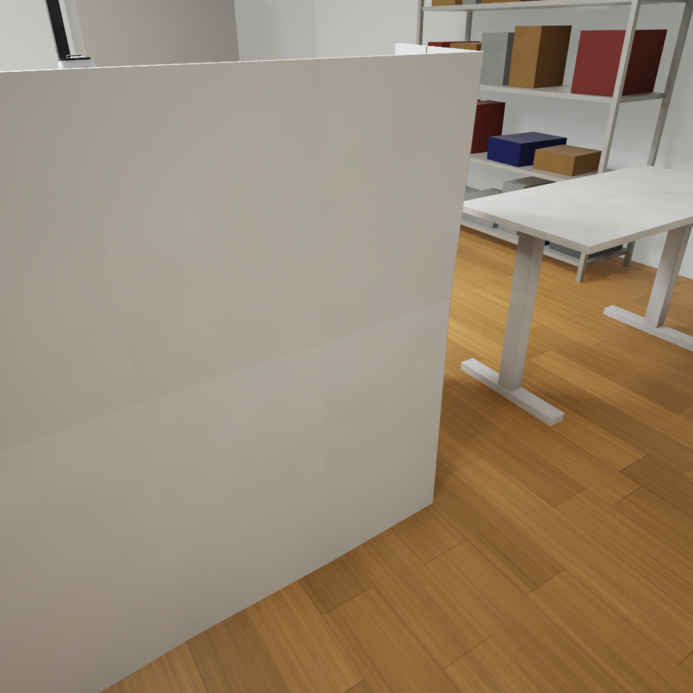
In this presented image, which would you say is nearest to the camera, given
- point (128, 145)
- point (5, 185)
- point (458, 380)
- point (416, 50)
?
point (5, 185)

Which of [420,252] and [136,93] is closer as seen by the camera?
[136,93]

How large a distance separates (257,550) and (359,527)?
1.095 feet

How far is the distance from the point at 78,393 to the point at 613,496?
1.620 meters

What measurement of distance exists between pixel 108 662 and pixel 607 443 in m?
1.714

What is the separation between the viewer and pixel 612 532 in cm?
169.8

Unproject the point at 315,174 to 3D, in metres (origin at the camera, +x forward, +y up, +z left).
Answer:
(1.054, 0.320, 0.058)

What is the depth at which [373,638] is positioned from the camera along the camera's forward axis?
1.411 metres

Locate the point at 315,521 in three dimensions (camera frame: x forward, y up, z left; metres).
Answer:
(1.504, -0.464, 0.082)

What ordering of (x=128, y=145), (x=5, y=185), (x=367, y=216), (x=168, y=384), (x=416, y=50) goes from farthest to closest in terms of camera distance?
(x=416, y=50) → (x=367, y=216) → (x=168, y=384) → (x=128, y=145) → (x=5, y=185)

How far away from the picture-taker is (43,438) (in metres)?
0.986

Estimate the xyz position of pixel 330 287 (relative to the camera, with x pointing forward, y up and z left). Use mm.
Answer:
(1204, 124, 34)

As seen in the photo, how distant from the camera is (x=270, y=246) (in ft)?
3.518

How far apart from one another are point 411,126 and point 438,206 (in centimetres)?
20.9

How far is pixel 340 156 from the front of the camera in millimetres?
1068

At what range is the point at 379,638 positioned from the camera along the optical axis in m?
1.411

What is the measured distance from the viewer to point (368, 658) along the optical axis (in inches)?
53.81

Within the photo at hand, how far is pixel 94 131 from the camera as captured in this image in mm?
818

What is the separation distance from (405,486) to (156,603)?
2.425 ft

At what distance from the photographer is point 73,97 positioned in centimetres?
78.4

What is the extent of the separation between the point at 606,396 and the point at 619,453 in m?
0.363

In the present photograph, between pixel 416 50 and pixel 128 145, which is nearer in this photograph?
pixel 128 145

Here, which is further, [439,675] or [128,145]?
[439,675]
